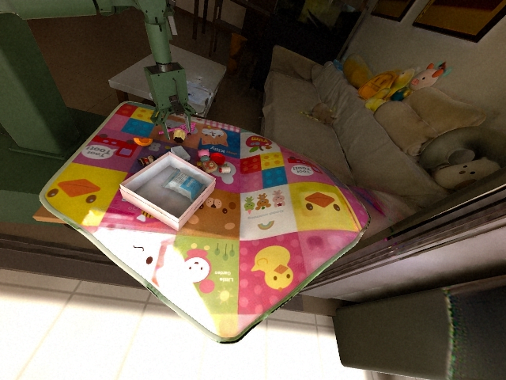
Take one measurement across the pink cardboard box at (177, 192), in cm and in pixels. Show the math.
True span ≈ 21.2 cm
Edges: (140, 170), (199, 206)
Span in pixels = sqrt((199 - 140)^2 + (206 - 170)^2) = 69 px
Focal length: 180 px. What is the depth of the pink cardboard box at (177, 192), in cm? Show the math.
Distance = focal length * true span / span in pixels = 180 * 21.2 / 69 = 55.3 cm
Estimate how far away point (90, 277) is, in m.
0.785
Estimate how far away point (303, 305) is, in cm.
100.4
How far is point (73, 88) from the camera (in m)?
1.494
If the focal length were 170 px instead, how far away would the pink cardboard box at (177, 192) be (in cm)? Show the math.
Distance = focal length * true span / span in pixels = 170 * 21.2 / 69 = 52.2 cm
